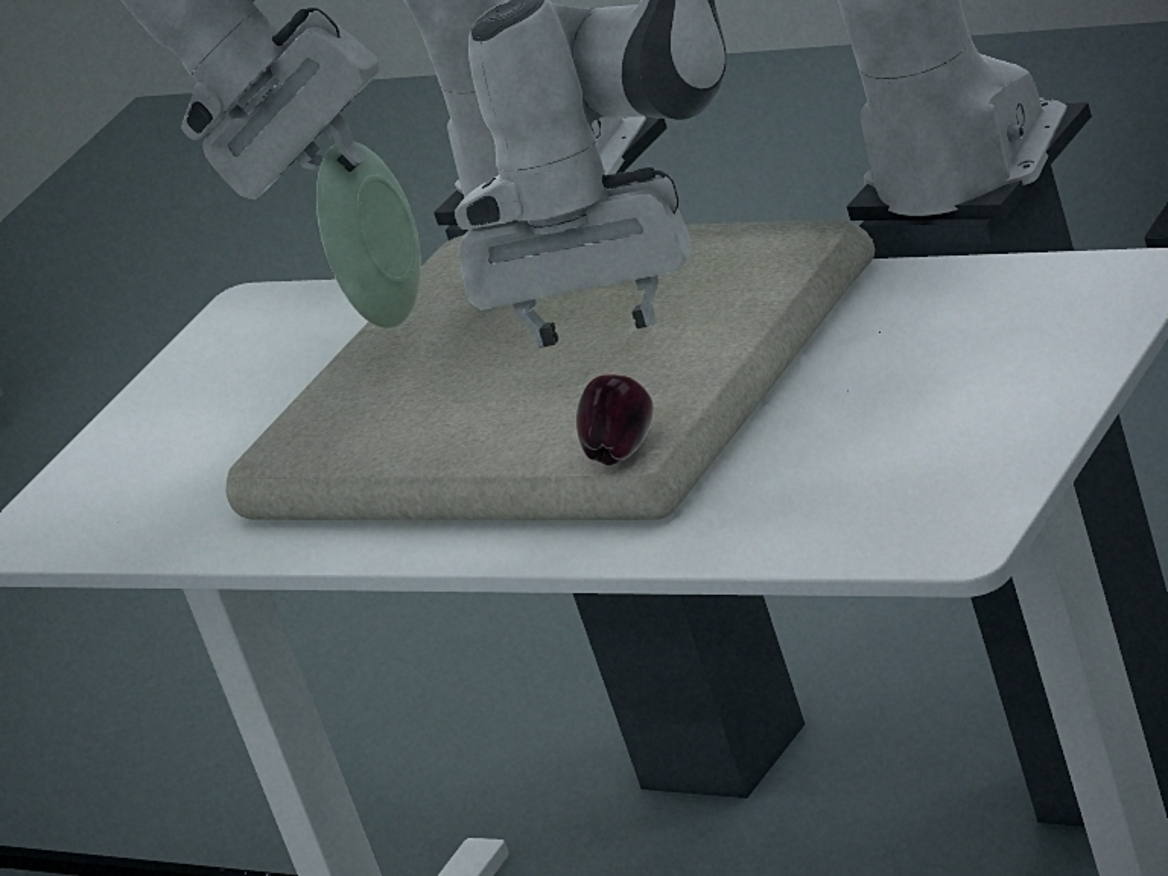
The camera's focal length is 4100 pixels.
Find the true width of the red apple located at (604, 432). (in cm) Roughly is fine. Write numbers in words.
six centimetres
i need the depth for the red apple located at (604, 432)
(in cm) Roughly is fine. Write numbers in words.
three hundred fifty-four centimetres
